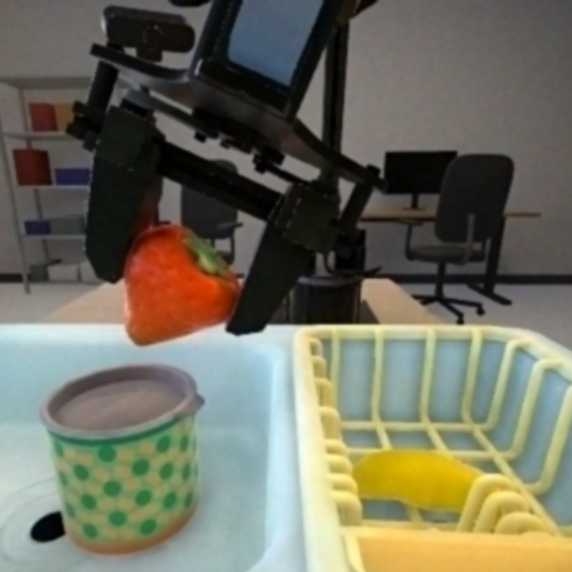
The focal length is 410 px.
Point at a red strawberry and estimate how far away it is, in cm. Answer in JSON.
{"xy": [192, 271], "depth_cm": 13.0}
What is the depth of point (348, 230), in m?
0.138
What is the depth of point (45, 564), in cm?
16.7
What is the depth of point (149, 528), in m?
0.168
